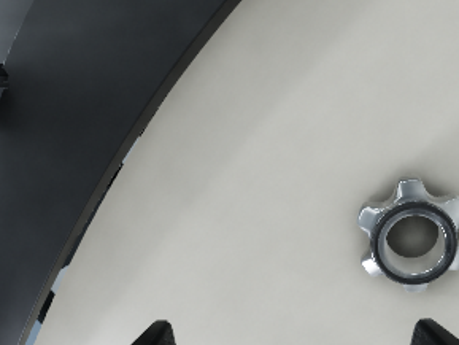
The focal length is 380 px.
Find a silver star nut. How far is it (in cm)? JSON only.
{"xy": [375, 215], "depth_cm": 15.8}
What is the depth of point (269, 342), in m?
0.206
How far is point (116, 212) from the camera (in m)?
0.208
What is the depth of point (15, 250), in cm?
20.3
